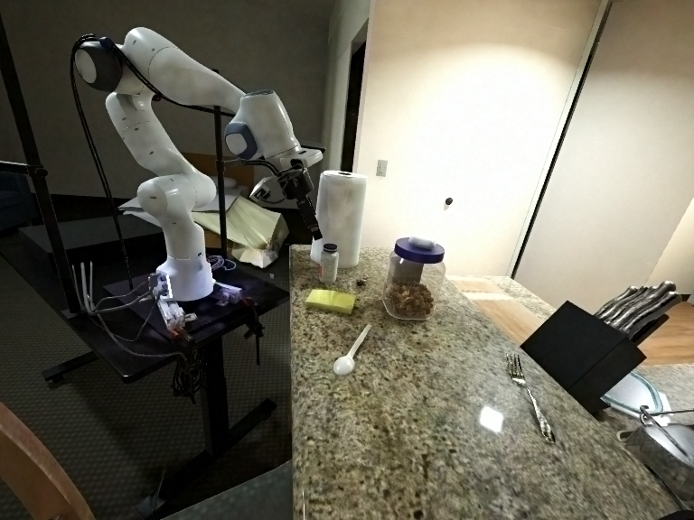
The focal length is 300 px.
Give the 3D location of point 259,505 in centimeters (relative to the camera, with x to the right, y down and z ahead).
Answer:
(-18.2, 51.2, 62.4)

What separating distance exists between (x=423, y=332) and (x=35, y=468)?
2.244ft

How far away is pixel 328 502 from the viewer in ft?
1.12

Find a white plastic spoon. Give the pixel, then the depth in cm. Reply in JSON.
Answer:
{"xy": [341, 368], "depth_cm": 52.6}

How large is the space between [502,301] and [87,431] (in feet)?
6.04

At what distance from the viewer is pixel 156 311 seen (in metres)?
0.97

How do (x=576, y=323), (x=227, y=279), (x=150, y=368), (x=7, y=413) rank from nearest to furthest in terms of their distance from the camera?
(x=7, y=413), (x=576, y=323), (x=150, y=368), (x=227, y=279)

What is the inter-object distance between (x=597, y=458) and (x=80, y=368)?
222.1 centimetres

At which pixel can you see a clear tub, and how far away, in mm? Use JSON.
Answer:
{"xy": [405, 287], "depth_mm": 664}

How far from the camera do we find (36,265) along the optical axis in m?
1.19

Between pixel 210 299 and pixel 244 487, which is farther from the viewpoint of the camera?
pixel 210 299

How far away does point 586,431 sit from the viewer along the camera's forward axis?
18.37 inches

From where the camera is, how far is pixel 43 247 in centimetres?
114.1

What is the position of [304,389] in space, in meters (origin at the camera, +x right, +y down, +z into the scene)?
(-0.070, 0.211, 0.485)

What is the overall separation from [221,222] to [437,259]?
0.97 meters

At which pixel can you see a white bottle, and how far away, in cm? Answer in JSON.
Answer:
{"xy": [330, 264], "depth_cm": 80.6}

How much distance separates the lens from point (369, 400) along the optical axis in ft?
1.57

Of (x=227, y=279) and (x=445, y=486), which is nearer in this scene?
(x=445, y=486)

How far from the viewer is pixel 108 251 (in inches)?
49.96

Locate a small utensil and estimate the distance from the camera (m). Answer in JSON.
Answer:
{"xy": [550, 438], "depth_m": 0.446}

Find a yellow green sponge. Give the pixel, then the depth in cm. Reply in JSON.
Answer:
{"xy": [315, 301], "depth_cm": 70.9}

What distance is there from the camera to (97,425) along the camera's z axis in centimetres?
136.5

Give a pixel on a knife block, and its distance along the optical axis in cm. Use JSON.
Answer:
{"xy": [602, 343], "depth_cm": 58.7}
